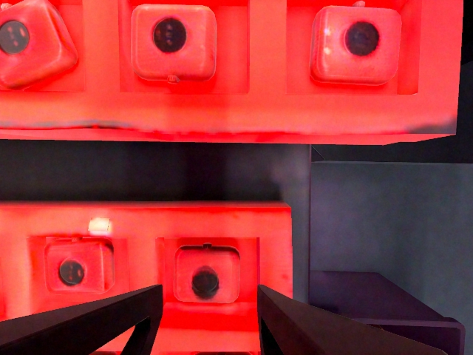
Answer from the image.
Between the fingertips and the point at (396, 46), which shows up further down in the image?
The fingertips are further down in the image.
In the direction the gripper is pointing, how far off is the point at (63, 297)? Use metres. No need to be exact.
Projected onto the approach axis, the distance from the fingertips to the point at (63, 297) comes to 0.04 m.
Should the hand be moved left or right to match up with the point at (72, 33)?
To bring the tool in line with the point at (72, 33), nudge it left.
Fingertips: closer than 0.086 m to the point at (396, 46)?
No
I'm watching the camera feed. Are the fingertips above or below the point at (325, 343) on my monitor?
In the photo, the fingertips are above the point at (325, 343).
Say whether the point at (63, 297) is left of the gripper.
Yes
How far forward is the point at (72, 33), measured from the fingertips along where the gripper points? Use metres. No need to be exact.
The along-axis distance from the fingertips to the point at (72, 33) works out to 0.02 m.
